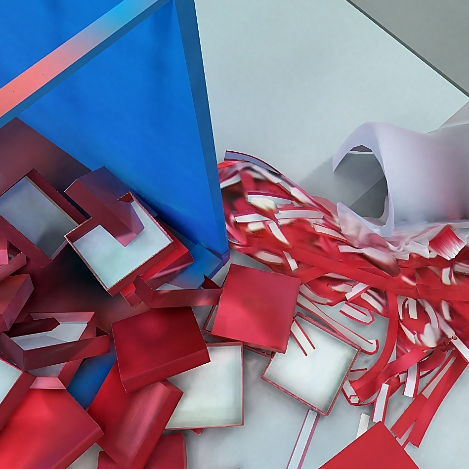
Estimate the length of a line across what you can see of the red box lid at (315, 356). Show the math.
Real span ~ 9.3 cm
Edge pixels: (293, 397), (331, 330)
Span in pixels = sqrt((331 - 293)**2 + (397 - 330)**2) = 77 px
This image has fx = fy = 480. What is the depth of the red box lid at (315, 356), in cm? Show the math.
Distance = focal length * real span / span in pixels = 480 * 9.3 / 77 = 58.0 cm
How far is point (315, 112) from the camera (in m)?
0.74
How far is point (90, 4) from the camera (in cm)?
30.5
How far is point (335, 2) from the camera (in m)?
0.84
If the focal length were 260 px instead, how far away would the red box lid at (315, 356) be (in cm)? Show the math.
Distance = focal length * real span / span in pixels = 260 * 9.3 / 77 = 31.4 cm
